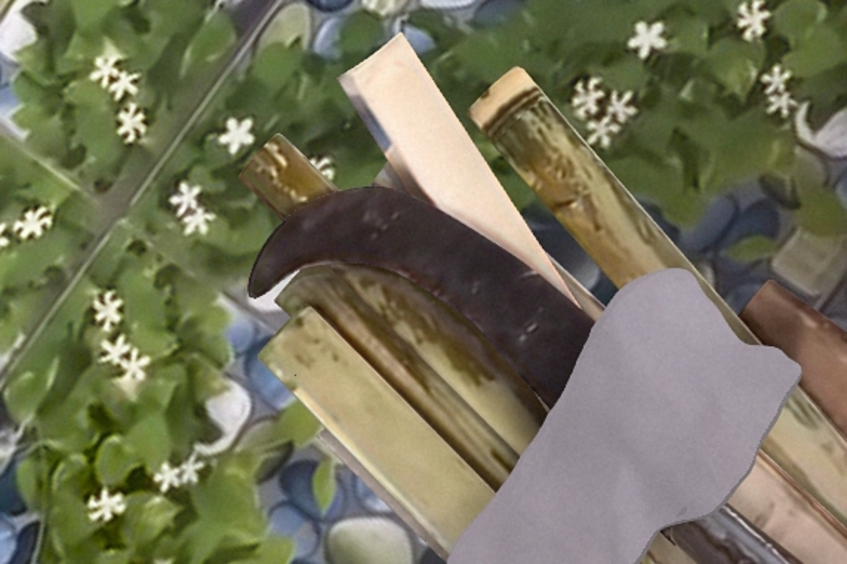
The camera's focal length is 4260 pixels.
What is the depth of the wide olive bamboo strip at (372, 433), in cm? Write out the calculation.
Real span ≈ 3.7 cm
Edge pixels: (351, 455), (405, 401)
Span in the image = √((405 - 351)² + (455 - 401)²) = 76 px
Distance from the camera = focal length × real span / span in the image = 4260 × 3.7 / 76 = 207.4 cm
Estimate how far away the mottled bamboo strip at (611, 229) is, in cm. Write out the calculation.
Real span ≈ 3.4 cm
Edge pixels: (586, 251), (639, 205)
Span in the image = √((639 - 586)² + (251 - 205)²) = 70 px
Distance from the camera = focal length × real span / span in the image = 4260 × 3.4 / 70 = 206.9 cm
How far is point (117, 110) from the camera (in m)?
2.524
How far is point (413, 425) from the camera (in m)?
2.047
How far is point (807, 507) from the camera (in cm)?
194.6
